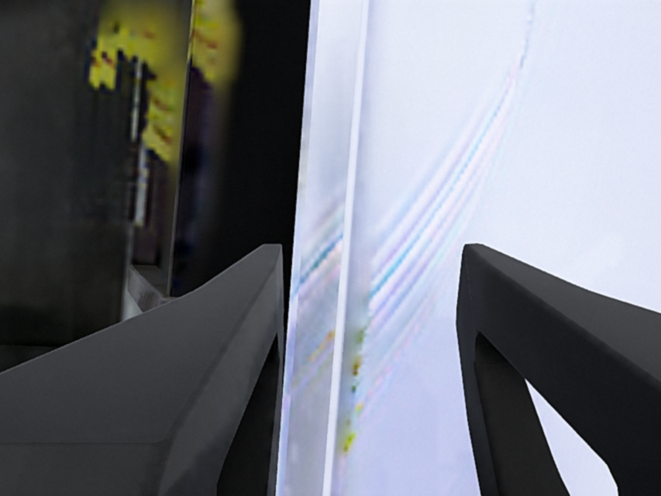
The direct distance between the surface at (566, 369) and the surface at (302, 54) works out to 82.4 cm.
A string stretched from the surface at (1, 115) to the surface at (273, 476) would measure 93.9 cm.
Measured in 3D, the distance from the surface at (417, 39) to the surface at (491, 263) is 10.8 cm.
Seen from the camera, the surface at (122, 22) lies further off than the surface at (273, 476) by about 87.6 cm.
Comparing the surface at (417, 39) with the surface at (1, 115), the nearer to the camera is the surface at (417, 39).
